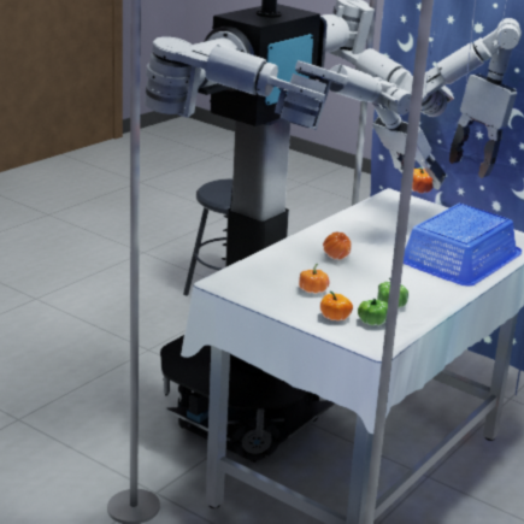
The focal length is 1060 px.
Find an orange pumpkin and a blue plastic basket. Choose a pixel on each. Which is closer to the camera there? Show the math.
Orange pumpkin: at (331, 302), depth ≈ 270.5 cm
Blue plastic basket: at (442, 224), depth ≈ 310.8 cm
Comparison: 270.5 < 310.8
Closer to the camera: orange pumpkin
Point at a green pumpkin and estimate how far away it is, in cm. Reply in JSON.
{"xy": [365, 313], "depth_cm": 270.4}
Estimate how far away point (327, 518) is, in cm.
291.0
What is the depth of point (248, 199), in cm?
318.3
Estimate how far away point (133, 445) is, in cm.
301.5
